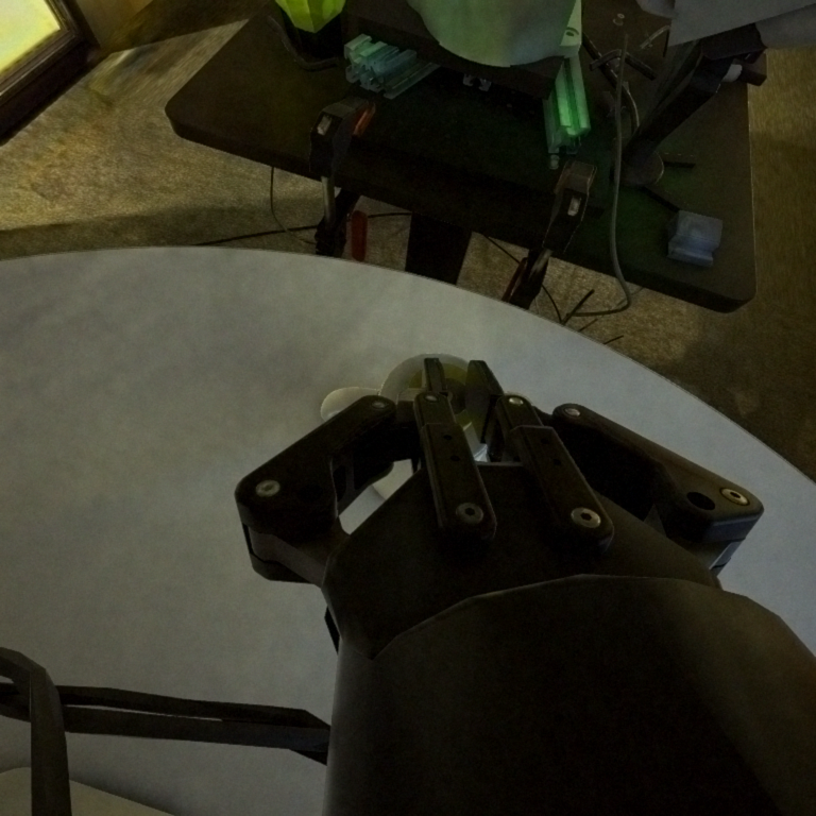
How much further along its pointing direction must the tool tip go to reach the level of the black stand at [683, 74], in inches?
Depth-wise, along the approach, the black stand at [683, 74] lies in front of the fingers by 10.2 inches.
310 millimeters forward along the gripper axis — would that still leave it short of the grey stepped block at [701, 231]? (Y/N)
N
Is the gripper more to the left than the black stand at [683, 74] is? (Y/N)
Y
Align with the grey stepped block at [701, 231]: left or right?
Relative to my fingers, the grey stepped block at [701, 231] is on my right.
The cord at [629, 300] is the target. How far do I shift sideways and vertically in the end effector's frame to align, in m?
To line the gripper up with the cord at [629, 300] in its own frame, it should move 0.198 meters right and 0.017 meters down.
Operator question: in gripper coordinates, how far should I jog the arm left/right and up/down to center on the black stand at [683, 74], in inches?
Aligning the claw with the black stand at [683, 74] in the tool frame takes 9.0 inches right and 6.2 inches up.
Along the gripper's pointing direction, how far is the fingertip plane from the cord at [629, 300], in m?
Along the tool axis, the cord at [629, 300] sits beyond the tool tip by 0.193 meters.
